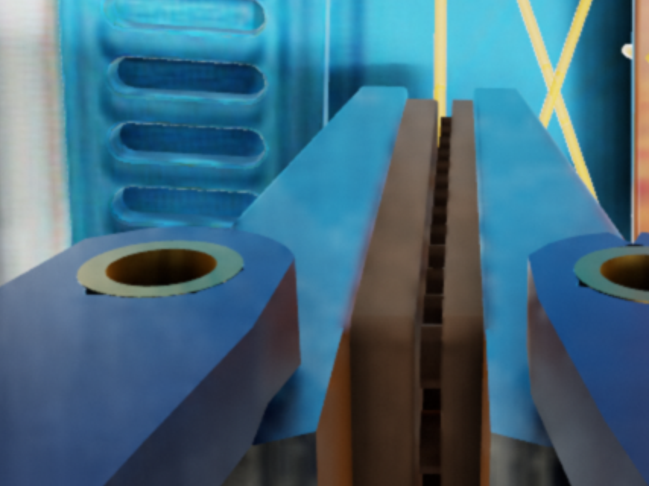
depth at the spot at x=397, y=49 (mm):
115
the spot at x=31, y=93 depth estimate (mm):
122
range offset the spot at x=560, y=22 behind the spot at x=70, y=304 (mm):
76
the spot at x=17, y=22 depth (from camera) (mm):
120
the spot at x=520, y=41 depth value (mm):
114
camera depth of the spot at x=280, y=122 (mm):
115
